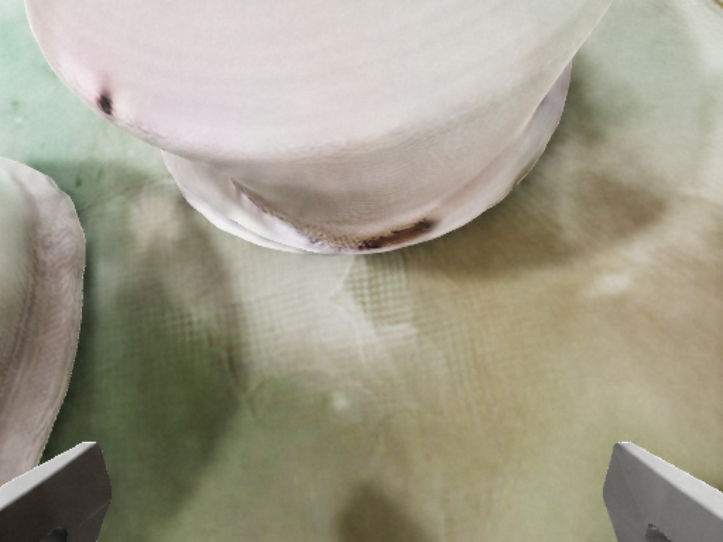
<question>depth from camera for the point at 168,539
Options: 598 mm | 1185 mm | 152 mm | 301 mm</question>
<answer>152 mm</answer>
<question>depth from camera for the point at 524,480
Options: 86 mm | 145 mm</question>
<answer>145 mm</answer>
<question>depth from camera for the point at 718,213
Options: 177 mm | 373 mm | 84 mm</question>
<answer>177 mm</answer>
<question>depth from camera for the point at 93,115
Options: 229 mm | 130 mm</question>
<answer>229 mm</answer>
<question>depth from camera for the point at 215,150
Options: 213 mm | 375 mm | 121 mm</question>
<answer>121 mm</answer>
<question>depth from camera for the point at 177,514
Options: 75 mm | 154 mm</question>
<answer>154 mm</answer>
